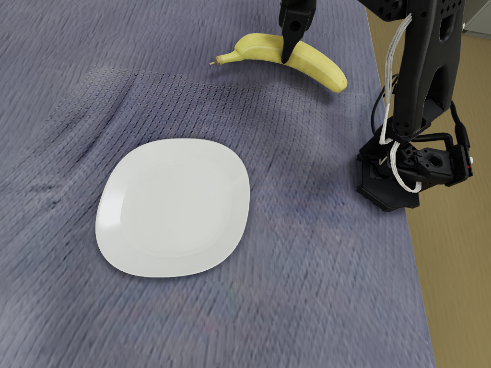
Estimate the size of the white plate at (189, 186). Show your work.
Actual span ≈ 20.2 cm
Edges: (97, 207), (248, 207)
Span in the image = 248 - 97 = 151 px
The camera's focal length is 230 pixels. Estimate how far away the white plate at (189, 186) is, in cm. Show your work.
Distance = focal length × actual span / span in the image = 230 × 20.2 / 151 = 30.8 cm
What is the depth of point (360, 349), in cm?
28.4
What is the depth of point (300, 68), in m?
0.409
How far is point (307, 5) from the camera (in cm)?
31.4
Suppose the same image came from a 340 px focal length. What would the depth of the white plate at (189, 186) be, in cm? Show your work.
Distance = focal length × actual span / span in the image = 340 × 20.2 / 151 = 45.5 cm
